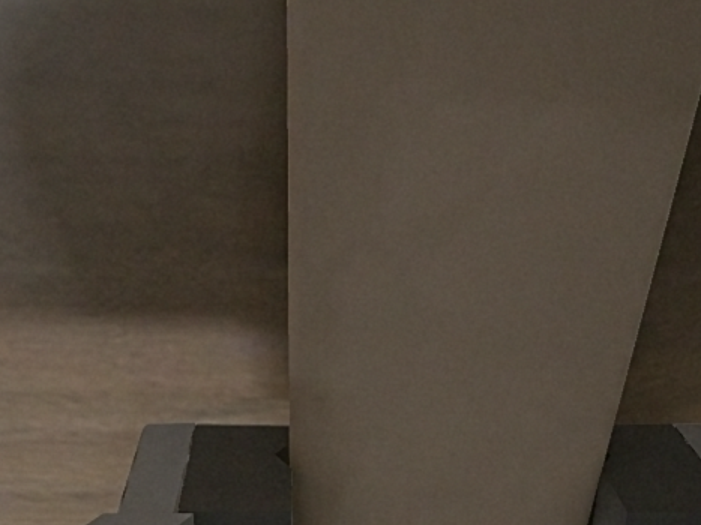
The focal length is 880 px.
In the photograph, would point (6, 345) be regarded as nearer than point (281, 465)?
No

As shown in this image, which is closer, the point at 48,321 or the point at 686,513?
the point at 686,513

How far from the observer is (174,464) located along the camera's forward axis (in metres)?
0.078

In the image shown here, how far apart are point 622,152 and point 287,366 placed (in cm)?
5.4

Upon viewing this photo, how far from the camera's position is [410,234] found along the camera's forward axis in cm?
6.6

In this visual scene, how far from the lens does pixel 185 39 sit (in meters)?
0.083

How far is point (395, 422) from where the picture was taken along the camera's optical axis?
7.5cm

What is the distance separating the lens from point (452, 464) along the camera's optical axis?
3.05 inches

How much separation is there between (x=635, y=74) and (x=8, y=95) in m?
0.058

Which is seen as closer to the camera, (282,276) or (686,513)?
(686,513)

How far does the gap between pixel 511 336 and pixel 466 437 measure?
11mm

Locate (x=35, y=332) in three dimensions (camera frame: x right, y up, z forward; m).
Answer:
(-0.037, -0.008, 0.100)

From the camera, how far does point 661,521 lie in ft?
0.243

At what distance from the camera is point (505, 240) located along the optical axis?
0.066m

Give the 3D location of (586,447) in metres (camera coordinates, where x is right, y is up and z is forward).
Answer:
(0.020, -0.016, 0.076)

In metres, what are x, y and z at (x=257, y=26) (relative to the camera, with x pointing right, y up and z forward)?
(-0.009, 0.022, 0.083)

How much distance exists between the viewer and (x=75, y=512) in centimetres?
11.6

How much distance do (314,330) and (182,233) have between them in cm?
2.9

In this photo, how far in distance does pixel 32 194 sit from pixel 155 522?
40mm

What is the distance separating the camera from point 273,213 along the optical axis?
0.093m
